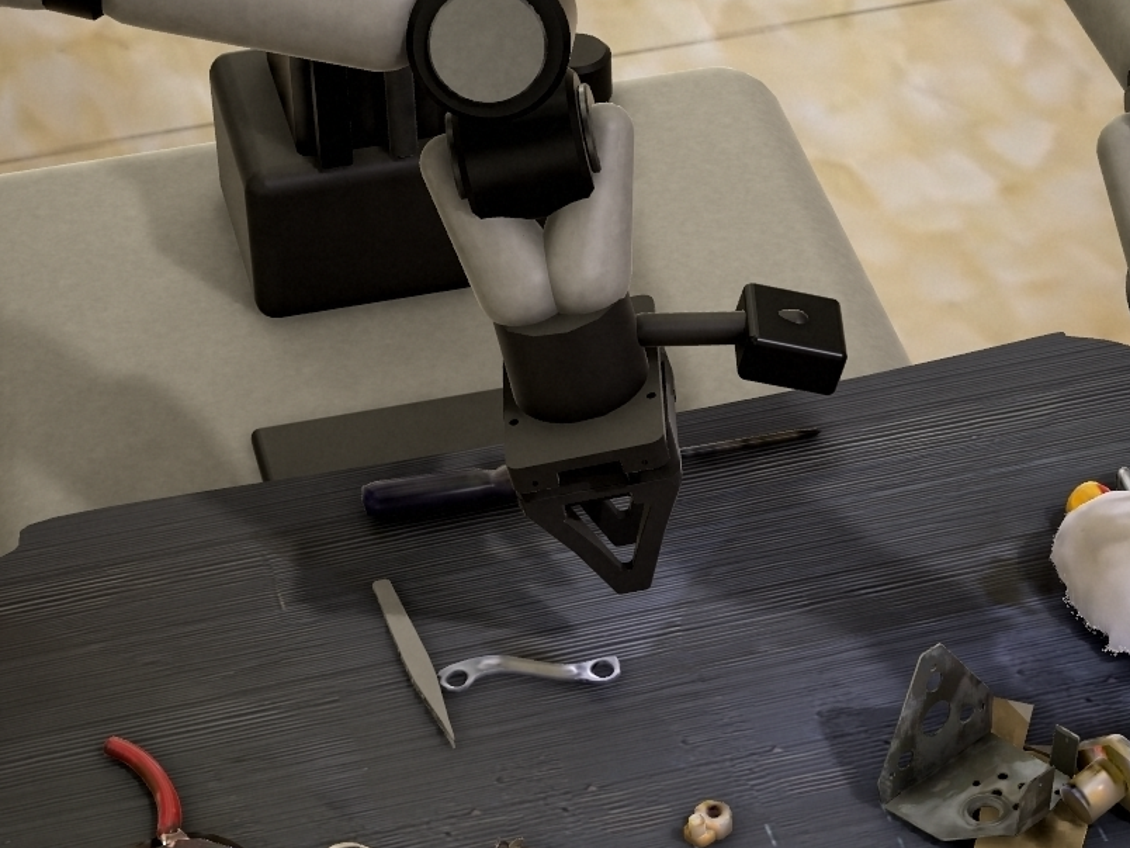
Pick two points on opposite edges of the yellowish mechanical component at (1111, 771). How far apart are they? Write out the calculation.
True size ≈ 3.0 cm
Endpoints: (1111, 807), (1113, 734)
Size in pixels = √((1113 − 1111)² + (807 − 734)²) = 73 px
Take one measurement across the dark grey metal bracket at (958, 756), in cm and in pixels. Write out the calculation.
True size ≈ 7.1 cm
Endpoints: (899, 717), (1045, 815)
Size in pixels = √((1045 − 899)² + (815 − 717)²) = 176 px
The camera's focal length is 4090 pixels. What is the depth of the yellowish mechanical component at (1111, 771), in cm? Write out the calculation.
Distance = focal length × true size / size in pixels = 4090 × 3.0 / 73 = 168.1 cm
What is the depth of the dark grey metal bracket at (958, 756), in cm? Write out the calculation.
Distance = focal length × true size / size in pixels = 4090 × 7.1 / 176 = 165.0 cm
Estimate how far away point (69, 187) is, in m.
2.147
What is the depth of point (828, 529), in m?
1.831
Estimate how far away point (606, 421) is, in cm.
165.2
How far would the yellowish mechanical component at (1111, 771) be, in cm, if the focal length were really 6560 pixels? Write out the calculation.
Distance = focal length × true size / size in pixels = 6560 × 3.0 / 73 = 269.6 cm
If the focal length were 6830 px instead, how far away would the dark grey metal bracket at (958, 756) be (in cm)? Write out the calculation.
Distance = focal length × true size / size in pixels = 6830 × 7.1 / 176 = 275.5 cm
